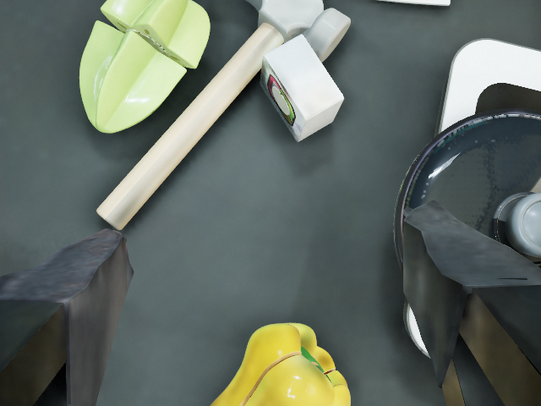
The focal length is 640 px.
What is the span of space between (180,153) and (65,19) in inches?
3.91

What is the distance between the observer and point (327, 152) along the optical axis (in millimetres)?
326

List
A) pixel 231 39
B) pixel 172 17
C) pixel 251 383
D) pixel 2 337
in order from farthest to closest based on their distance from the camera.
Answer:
pixel 231 39 > pixel 172 17 > pixel 251 383 > pixel 2 337

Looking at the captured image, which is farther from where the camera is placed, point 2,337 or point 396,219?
point 396,219

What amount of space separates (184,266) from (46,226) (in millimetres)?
70

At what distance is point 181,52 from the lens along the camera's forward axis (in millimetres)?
297

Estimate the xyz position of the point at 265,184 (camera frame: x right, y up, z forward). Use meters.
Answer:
(-0.003, 0.009, 0.320)

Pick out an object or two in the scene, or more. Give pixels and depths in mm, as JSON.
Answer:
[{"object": "toy star fruit", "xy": [138, 85], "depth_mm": 296}, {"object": "white sushi slice", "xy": [289, 79], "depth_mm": 292}, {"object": "toy hammer", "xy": [144, 180], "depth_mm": 300}]

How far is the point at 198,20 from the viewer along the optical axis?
30.3 cm

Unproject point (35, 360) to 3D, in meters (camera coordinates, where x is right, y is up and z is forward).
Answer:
(-0.031, -0.020, 0.082)

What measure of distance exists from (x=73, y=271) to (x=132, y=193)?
0.204 meters

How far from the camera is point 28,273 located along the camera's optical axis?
9.8 cm

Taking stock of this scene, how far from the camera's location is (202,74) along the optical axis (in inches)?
12.98

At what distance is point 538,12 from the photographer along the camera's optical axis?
348 mm

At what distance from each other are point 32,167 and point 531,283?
0.909ft

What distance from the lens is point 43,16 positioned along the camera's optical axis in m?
0.331

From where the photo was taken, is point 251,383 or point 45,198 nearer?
point 251,383

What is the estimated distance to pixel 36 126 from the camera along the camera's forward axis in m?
0.319
